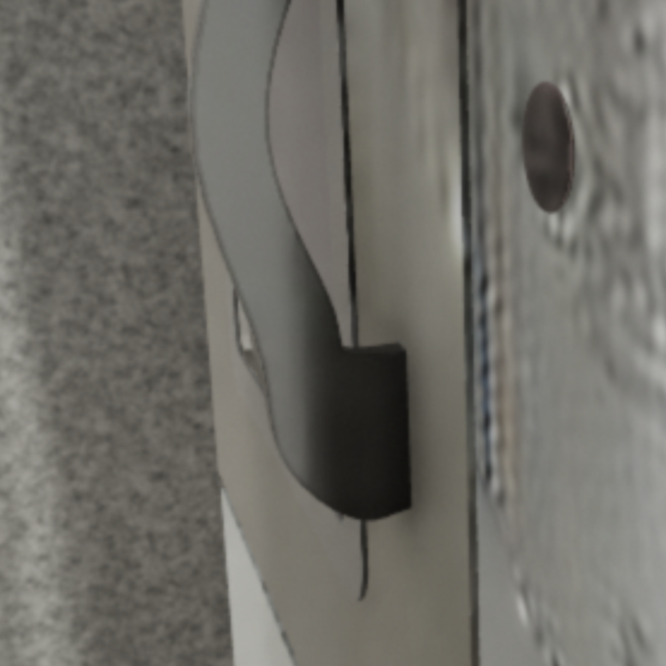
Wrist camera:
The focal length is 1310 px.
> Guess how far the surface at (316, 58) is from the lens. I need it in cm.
approx. 28.4 cm
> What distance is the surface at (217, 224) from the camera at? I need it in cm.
approx. 21.0 cm
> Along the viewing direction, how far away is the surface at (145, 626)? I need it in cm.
approx. 80.0 cm
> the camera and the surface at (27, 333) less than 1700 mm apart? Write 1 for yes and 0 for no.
1
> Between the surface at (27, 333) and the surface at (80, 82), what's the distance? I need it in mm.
approx. 139 mm
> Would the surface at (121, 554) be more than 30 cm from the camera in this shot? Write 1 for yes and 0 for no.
1
